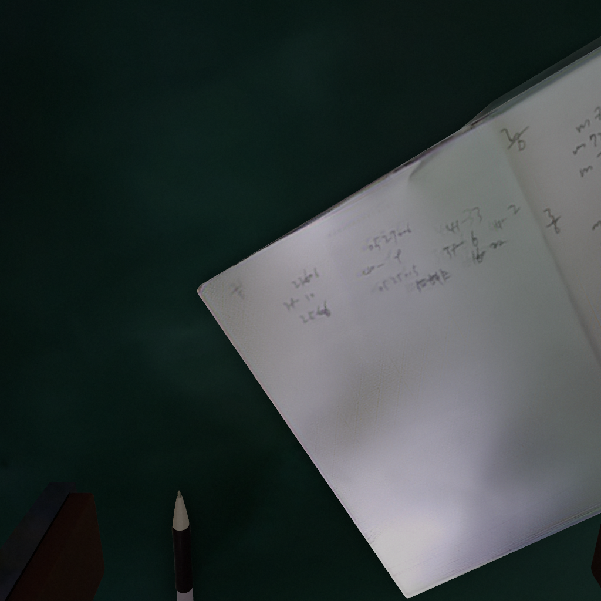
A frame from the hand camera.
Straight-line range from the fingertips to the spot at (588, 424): twenty-two centimetres.
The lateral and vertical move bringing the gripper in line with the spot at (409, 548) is five centimetres to the right and fifteen centimetres down.
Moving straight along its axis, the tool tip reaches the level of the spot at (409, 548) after fifteen centimetres.
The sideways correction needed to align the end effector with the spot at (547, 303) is ten centimetres to the right.
